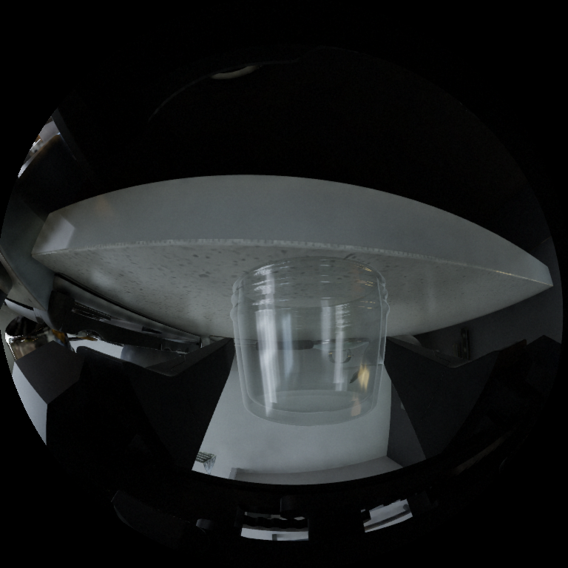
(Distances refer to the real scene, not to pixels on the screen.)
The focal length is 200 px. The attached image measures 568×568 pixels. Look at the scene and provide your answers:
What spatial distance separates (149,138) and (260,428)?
0.789m

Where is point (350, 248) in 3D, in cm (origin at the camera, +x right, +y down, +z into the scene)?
(2.4, -1.3, 7.0)

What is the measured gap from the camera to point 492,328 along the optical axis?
25.7 cm

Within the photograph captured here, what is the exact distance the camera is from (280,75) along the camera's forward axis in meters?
0.110

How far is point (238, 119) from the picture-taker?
15.6cm

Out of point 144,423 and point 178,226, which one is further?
point 178,226

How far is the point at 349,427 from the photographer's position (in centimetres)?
58.1

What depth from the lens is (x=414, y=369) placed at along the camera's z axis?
69 millimetres

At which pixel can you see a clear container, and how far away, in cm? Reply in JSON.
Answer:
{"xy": [333, 361], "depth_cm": 6.2}

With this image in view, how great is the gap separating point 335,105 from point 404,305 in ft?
0.679

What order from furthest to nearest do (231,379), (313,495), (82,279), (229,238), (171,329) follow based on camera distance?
(231,379), (171,329), (82,279), (229,238), (313,495)

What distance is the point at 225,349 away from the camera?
0.297 ft

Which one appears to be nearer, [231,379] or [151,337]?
[151,337]

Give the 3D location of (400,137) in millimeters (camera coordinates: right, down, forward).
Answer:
(138, -174, 161)

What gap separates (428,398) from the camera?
57 mm

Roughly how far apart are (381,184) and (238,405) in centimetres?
72.9

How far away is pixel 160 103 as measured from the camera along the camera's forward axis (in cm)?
0.9

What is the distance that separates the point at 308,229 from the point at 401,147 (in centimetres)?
22.7
